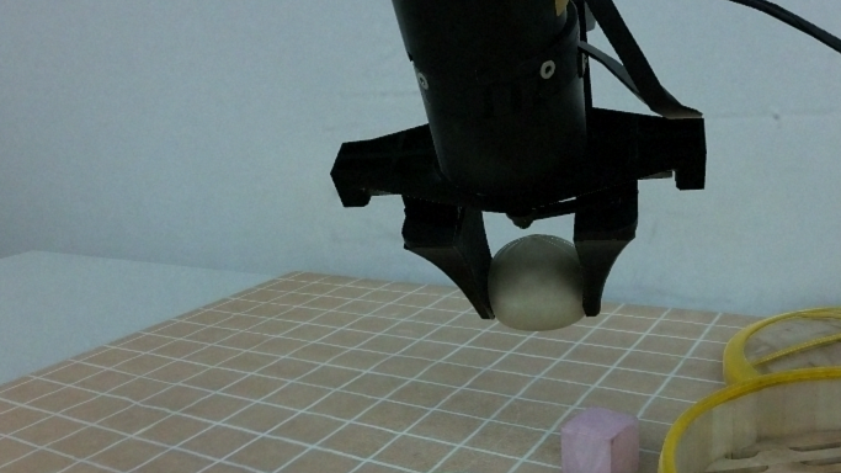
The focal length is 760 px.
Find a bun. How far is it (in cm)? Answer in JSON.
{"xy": [541, 269], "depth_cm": 33.3}
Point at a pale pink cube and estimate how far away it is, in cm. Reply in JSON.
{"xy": [602, 431], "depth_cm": 44.2}
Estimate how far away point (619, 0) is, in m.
0.69
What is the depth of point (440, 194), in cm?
28.3
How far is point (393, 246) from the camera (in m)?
0.90
